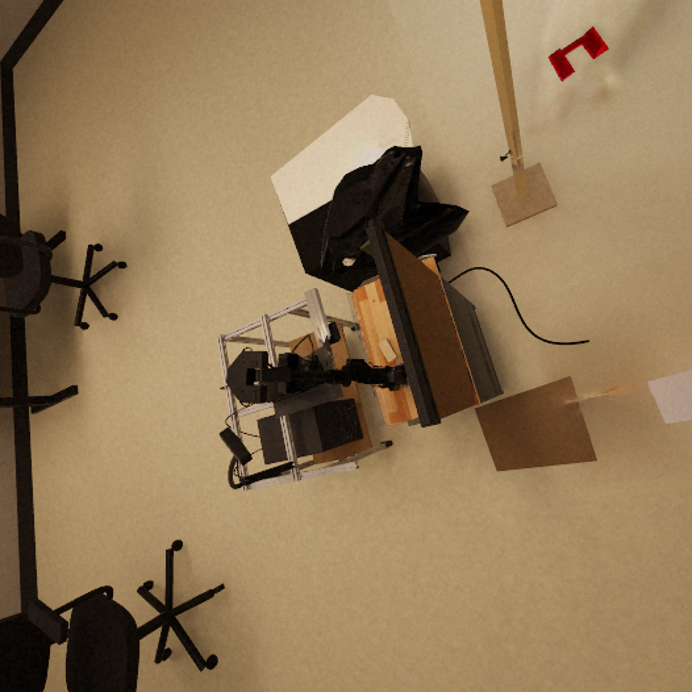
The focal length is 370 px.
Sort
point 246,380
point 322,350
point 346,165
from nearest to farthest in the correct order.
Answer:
point 246,380 → point 322,350 → point 346,165

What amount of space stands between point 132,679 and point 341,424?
4.733 feet

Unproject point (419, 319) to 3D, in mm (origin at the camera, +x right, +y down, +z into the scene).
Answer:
(133, -49, 679)

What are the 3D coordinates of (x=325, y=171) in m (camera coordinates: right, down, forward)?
(-0.067, -0.575, 1.217)

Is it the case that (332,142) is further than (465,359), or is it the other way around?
(332,142)

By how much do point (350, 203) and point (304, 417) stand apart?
0.694 m

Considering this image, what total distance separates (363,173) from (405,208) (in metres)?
0.198

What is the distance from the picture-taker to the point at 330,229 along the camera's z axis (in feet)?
3.663

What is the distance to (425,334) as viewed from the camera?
684 mm

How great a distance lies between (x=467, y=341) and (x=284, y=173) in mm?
855

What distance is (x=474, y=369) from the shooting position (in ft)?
3.307

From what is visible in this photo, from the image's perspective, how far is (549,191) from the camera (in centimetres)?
133.7

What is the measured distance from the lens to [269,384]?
1113 millimetres

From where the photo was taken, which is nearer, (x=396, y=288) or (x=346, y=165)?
(x=396, y=288)

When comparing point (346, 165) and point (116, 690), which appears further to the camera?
point (116, 690)

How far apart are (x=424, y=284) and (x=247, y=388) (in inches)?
16.74

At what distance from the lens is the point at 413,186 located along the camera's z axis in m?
1.049

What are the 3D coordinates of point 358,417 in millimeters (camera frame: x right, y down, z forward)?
(49, 281, 1473)

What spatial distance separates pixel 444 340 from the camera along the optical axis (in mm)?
801

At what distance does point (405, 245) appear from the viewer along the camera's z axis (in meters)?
1.226

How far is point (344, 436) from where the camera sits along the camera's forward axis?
133.6 centimetres

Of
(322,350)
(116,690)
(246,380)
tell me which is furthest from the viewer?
(116,690)

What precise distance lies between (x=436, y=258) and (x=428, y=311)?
81.3 centimetres
